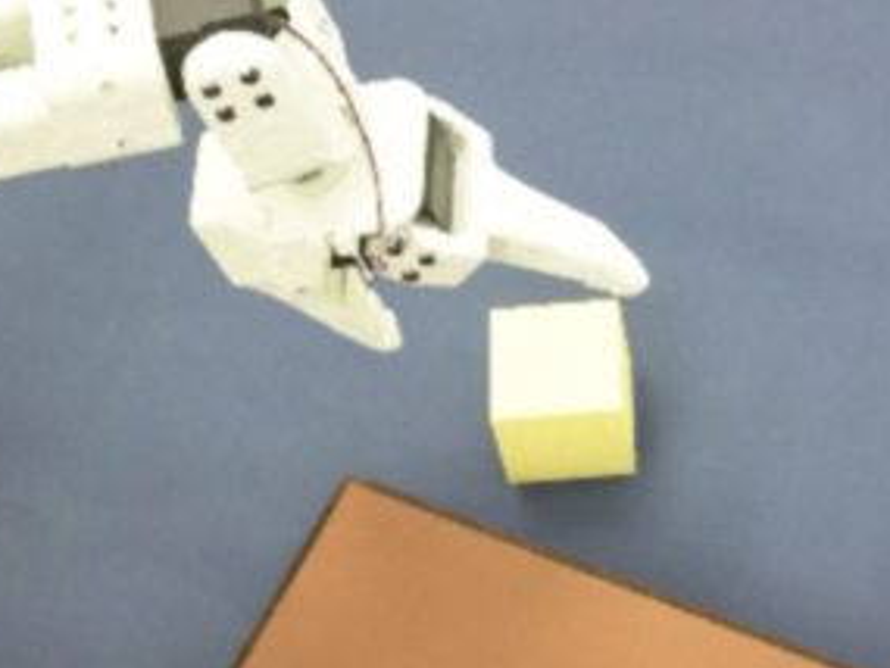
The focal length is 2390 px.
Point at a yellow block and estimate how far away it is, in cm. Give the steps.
Position in the image: (573, 357)
Opposite edges: (553, 306), (567, 476)
Apparent size = √((567 − 553)² + (476 − 306)²) = 171 px
Real size ≈ 5.4 cm
Depth = focal length × real size ÷ apparent size = 2390 × 5.4 ÷ 171 = 75.5 cm
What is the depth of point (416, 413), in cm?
77.8
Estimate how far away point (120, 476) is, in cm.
77.7
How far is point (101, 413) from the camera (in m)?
0.79
